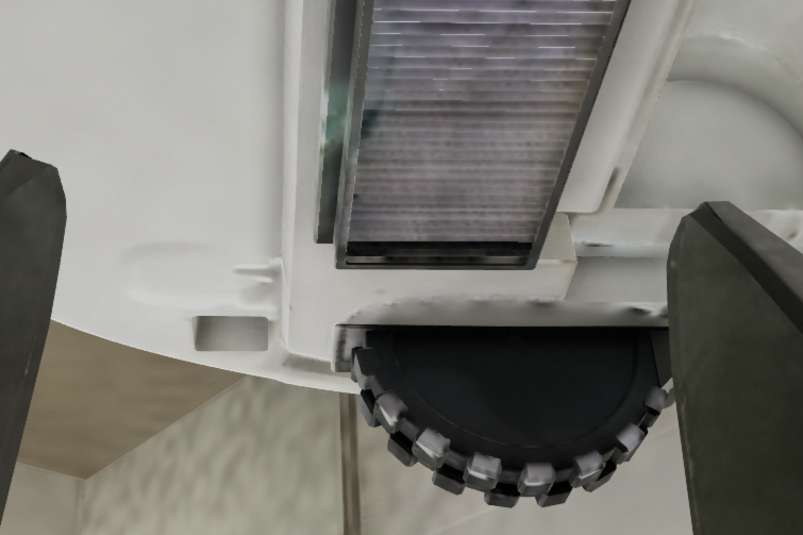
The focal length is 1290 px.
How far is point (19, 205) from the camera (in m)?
0.132
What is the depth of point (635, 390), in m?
0.293
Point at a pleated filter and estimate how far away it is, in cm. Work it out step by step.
Pixel: (432, 96)
Edge pixels: (326, 24), (615, 44)
Span in pixels = √((615 - 326)² + (44 - 24)²) = 290 px
Real span ≈ 4.5 cm
Depth = focal length · real span / span in pixels = 1290 · 4.5 / 290 = 20.0 cm
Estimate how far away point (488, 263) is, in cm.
25.4
